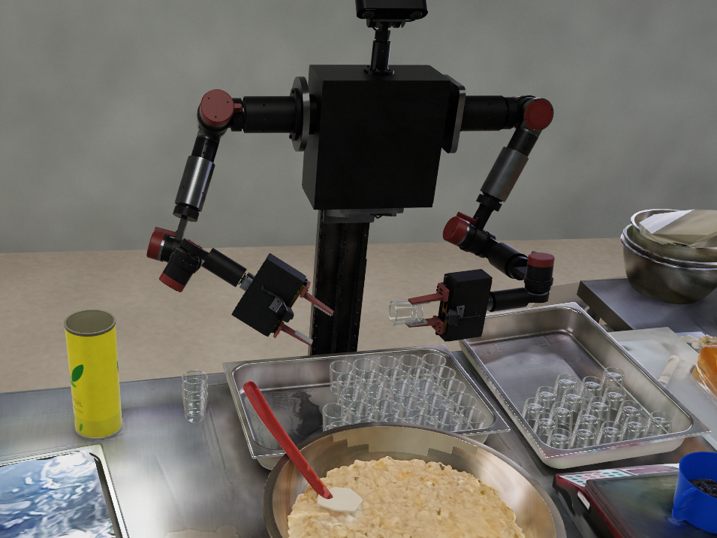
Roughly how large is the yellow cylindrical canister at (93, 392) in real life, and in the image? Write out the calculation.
Physical size ≈ 25.7 cm
Opposite edges: (88, 309), (97, 439)
Size in the image = sqrt((97 - 88)^2 + (439 - 309)^2) = 130 px
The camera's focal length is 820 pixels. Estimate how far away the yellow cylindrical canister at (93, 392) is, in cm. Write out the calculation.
Depth = focal length * physical size / size in the image = 820 * 25.7 / 130 = 162.1 cm
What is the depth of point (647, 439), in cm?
153.4
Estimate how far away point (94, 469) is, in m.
1.44
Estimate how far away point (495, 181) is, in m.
1.92
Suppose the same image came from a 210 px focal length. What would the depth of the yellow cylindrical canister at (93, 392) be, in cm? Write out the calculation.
Depth = focal length * physical size / size in the image = 210 * 25.7 / 130 = 41.5 cm
